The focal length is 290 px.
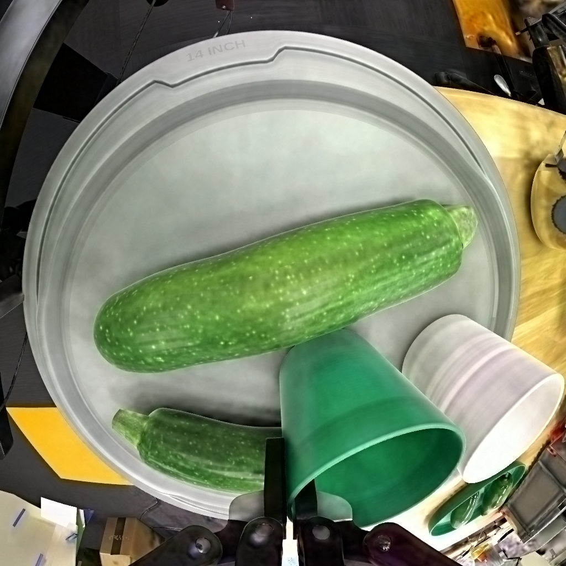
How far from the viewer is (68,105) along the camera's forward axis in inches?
9.10

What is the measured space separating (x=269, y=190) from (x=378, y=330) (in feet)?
0.326

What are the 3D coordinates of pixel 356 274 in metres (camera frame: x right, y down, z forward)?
(0.026, -0.003, 0.103)

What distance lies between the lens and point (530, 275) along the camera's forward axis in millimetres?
175

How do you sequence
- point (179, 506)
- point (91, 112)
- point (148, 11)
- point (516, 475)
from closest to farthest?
point (91, 112), point (148, 11), point (179, 506), point (516, 475)

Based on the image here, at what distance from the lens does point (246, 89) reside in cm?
10.8

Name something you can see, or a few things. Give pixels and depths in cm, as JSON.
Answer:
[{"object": "green vegetable", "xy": [501, 490], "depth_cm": 27.0}]

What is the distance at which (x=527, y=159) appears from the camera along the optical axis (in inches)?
5.62

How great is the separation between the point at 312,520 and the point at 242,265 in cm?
9.1

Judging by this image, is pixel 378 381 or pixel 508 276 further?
pixel 508 276

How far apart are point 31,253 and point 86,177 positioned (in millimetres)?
51

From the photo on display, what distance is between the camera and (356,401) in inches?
3.68

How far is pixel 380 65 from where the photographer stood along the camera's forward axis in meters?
0.105

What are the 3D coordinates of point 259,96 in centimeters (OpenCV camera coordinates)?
(-1.0, -8.3, 11.2)

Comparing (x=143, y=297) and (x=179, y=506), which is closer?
(x=143, y=297)

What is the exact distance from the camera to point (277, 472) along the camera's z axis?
90mm

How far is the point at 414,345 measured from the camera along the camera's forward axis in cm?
16.5

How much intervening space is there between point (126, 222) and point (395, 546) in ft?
0.539
